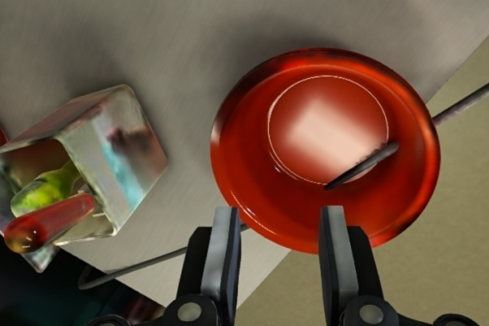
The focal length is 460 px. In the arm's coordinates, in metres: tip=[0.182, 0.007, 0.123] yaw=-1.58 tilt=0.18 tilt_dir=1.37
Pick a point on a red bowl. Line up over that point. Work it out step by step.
Red bowl: at (286, 118)
Going straight down, the gripper lands at: (327, 64)
Error right in the picture ≈ -0.032 m
Error up in the picture ≈ -0.055 m
Picture right, in the arm's axes = (cos(yaw), sin(yaw)) = (cos(-1.58), sin(-1.58)) = (-0.009, -1.000)
Picture up, in the arm's axes = (-sin(yaw), cos(yaw)) = (1.000, -0.009)
Move = error right * picture right + error up * picture up = -0.032 * (-0.009, -1.000) + (-0.055) * (1.000, -0.009) = (-0.055, 0.032) m
New position = tip + move = (0.182, 0.007) + (-0.055, 0.032) = (0.127, 0.039) m
Length of the move = sqrt((-0.055)^2 + 0.032^2) = 0.064 m
Already lined up (within 0.02 m)? 0.064 >= 0.02, so no
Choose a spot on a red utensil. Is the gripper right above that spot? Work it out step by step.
Red utensil: at (24, 239)
Going straight down, the gripper lands at: (327, 64)
Error right in the picture ≈ -0.132 m
Error up in the picture ≈ -0.050 m
Picture right, in the arm's axes = (cos(yaw), sin(yaw)) = (cos(-1.58), sin(-1.58)) = (-0.009, -1.000)
Picture up, in the arm's axes = (-sin(yaw), cos(yaw)) = (1.000, -0.009)
Move = error right * picture right + error up * picture up = -0.132 * (-0.009, -1.000) + (-0.050) * (1.000, -0.009) = (-0.049, 0.132) m
New position = tip + move = (0.182, 0.007) + (-0.049, 0.132) = (0.133, 0.139) m
Length of the move = sqrt((-0.049)^2 + 0.132^2) = 0.141 m
Lined up (within 0.02 m)? 0.141 >= 0.02, so no
